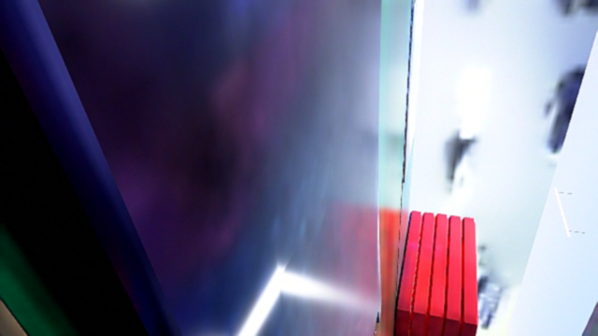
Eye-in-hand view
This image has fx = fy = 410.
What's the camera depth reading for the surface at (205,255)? about 0.07m
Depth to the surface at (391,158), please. about 0.65m
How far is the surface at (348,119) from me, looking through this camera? about 0.16m
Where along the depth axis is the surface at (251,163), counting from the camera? about 0.08m
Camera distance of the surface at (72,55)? about 0.04m
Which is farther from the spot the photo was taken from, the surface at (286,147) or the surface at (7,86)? the surface at (286,147)
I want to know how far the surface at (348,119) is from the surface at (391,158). about 0.51m
